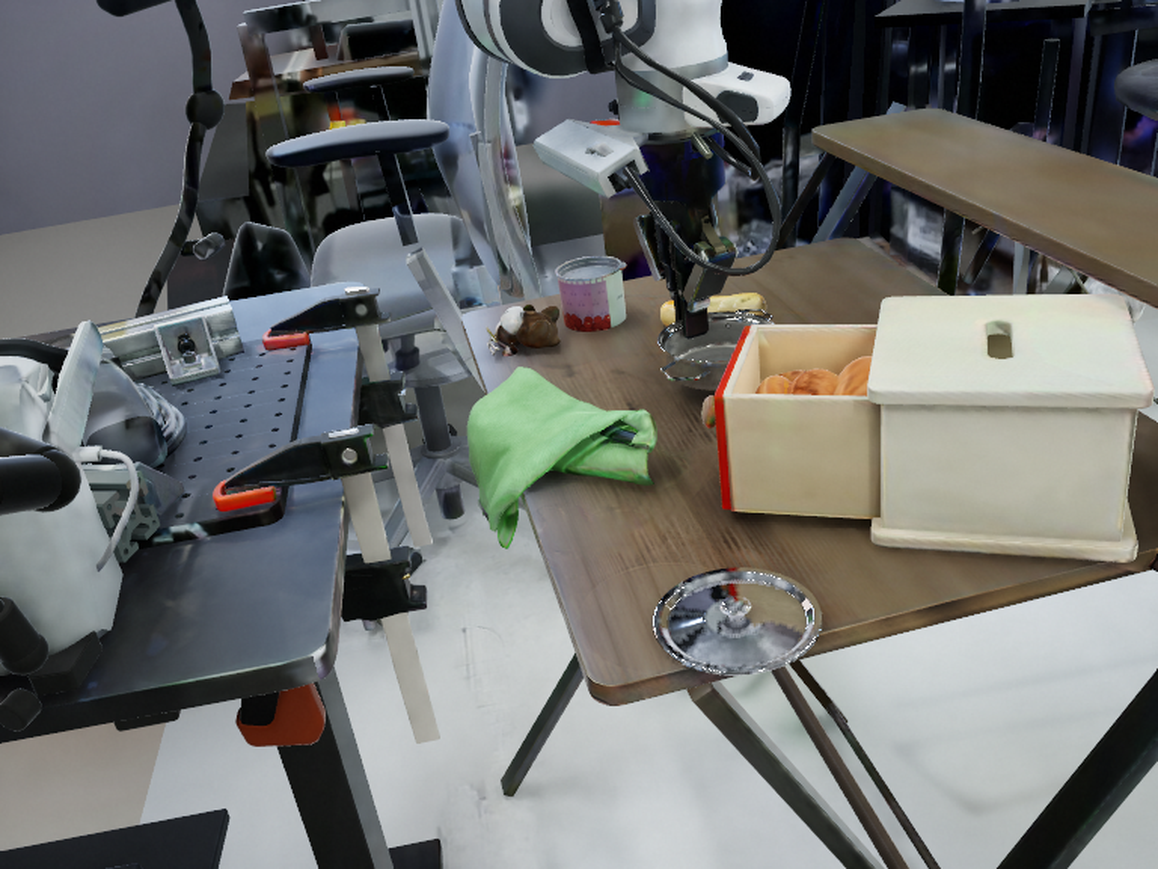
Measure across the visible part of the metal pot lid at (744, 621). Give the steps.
True span ~ 9.7 cm
Opposite edges: (653, 621), (822, 621)
Span in the image = 822 - 653 = 169 px
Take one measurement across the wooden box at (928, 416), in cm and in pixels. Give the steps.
True span ~ 24.5 cm
Opposite edges: (704, 402), (1135, 429)
Span in the image = sqrt((1135 - 704)**2 + (429 - 402)**2) = 432 px
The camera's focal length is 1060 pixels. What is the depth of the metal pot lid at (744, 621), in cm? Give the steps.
Depth = focal length * true span / span in the image = 1060 * 9.7 / 169 = 60.8 cm
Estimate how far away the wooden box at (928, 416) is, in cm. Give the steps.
Depth = focal length * true span / span in the image = 1060 * 24.5 / 432 = 60.1 cm
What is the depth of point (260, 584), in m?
0.60
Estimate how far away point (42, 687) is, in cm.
53.2
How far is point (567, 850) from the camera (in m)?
1.37
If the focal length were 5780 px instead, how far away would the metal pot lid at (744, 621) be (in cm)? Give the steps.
Depth = focal length * true span / span in the image = 5780 * 9.7 / 169 = 331.8 cm
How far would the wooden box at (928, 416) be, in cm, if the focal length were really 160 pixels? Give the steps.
Depth = focal length * true span / span in the image = 160 * 24.5 / 432 = 9.1 cm
